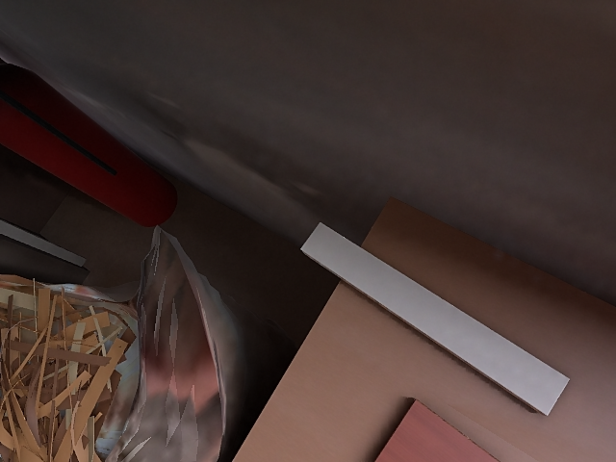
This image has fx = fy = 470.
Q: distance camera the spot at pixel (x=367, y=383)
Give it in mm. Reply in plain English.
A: The spot at pixel (x=367, y=383) lies at roughly 465 millimetres from the camera.
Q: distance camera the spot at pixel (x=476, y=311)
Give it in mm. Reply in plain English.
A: The spot at pixel (x=476, y=311) lies at roughly 460 millimetres from the camera.
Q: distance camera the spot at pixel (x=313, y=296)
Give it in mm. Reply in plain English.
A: The spot at pixel (x=313, y=296) lies at roughly 1340 millimetres from the camera.
